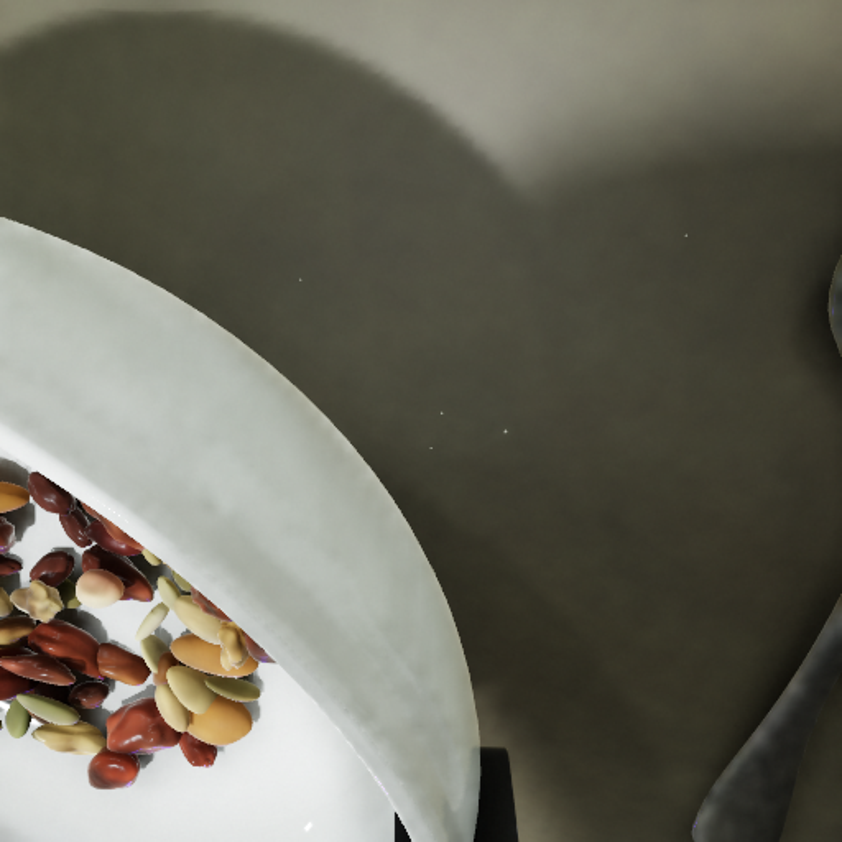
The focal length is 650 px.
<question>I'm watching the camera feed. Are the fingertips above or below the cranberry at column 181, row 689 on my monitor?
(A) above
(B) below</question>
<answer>B</answer>
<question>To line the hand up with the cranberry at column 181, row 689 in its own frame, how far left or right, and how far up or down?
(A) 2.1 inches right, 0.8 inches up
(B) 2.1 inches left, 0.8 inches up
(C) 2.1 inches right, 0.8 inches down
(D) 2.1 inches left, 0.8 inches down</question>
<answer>D</answer>
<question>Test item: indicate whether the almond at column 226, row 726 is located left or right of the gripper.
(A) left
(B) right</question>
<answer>A</answer>
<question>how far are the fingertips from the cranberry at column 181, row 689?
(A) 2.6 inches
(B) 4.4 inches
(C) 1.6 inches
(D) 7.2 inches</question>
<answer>A</answer>
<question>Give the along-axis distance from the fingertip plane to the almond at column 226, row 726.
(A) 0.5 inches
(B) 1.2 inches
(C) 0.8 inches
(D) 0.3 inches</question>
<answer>B</answer>
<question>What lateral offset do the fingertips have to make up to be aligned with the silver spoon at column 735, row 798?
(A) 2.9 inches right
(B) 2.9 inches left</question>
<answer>A</answer>
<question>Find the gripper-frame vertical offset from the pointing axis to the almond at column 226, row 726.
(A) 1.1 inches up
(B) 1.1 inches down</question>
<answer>B</answer>
